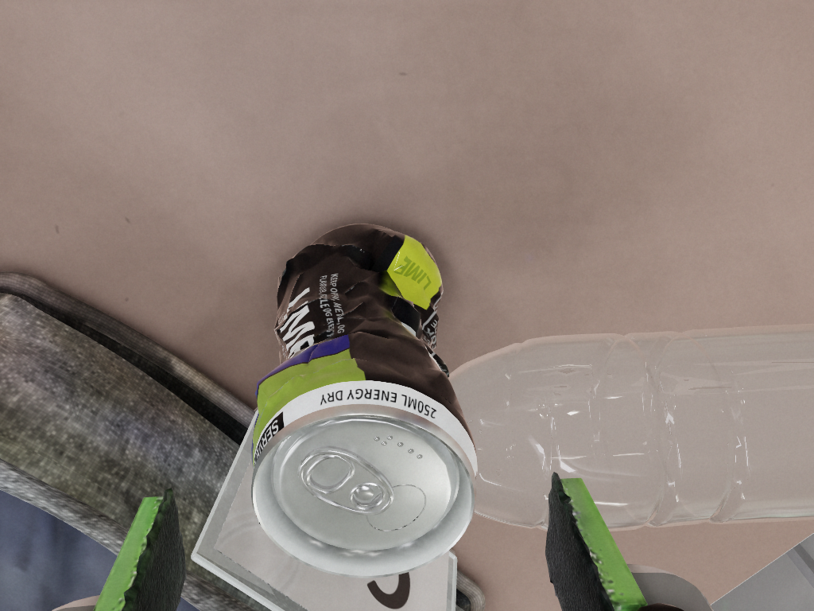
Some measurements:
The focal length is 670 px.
Find the left/right offset of pixel 10,557 relative to the tips of the gripper.

Left 6.8in

What about pixel 522,22, within 4in of the jaw tips? Reply YES or NO.

NO

Am I, at my fingertips, closer than 10in to pixel 172,271? Reply YES or NO.

YES

How far is pixel 10,557 beyond where the jaws currently end, along the gripper axis?

5.1in

